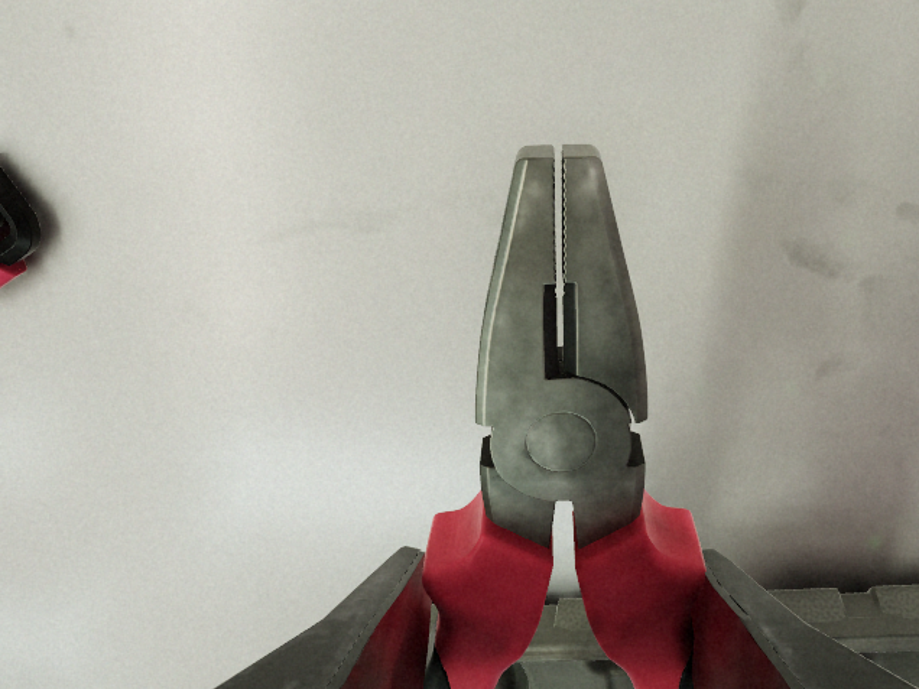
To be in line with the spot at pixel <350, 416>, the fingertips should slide 0.053 m left.
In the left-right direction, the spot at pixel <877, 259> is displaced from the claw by 0.066 m right.
